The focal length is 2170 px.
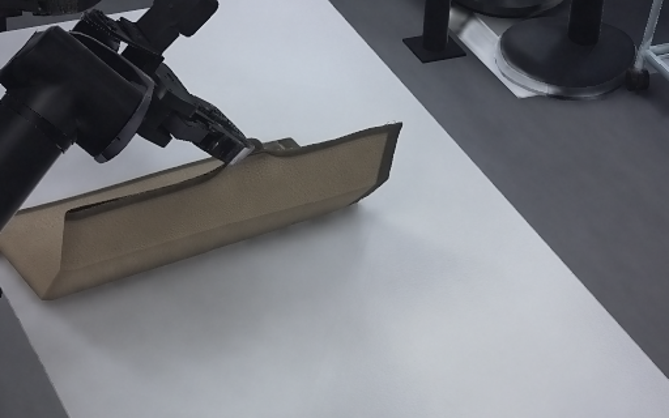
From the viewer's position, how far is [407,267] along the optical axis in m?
2.389

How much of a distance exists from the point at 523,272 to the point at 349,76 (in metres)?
0.459

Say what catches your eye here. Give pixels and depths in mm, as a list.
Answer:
- brown folded panel (278, 179): 2311 mm

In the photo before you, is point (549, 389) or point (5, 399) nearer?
point (549, 389)

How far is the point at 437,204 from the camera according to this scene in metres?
2.497

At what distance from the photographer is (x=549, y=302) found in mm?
2344

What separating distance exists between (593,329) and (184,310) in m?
0.434

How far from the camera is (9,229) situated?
2.407 m

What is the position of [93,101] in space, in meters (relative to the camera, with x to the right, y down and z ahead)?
(-0.217, -0.097, 1.959)

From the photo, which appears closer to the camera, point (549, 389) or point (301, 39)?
point (549, 389)

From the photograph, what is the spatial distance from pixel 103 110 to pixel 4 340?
1665 mm

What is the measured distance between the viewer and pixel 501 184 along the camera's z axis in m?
4.045

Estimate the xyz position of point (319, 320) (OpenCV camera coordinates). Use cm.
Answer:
(-1.6, 11.8, 229.9)

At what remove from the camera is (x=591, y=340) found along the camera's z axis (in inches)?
90.14

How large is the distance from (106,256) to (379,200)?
0.387 metres

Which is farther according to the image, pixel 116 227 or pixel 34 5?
pixel 34 5

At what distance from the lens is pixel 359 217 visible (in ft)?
8.095

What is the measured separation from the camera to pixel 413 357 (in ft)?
7.389
